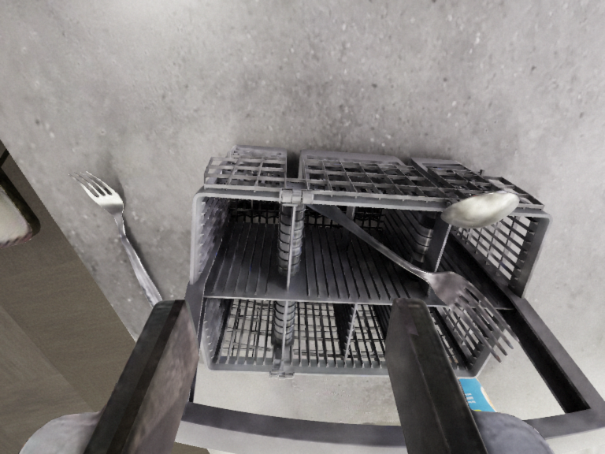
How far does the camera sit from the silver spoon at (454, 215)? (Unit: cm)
Approx. 18.4 centimeters
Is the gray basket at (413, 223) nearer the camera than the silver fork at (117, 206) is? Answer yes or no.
Yes
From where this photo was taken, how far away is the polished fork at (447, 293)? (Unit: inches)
Approx. 8.9 inches
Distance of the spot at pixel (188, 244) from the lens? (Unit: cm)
Approx. 33.9 centimeters
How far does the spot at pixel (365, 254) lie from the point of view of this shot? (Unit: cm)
Approx. 28.2 centimeters
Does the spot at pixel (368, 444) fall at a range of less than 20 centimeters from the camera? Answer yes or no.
Yes
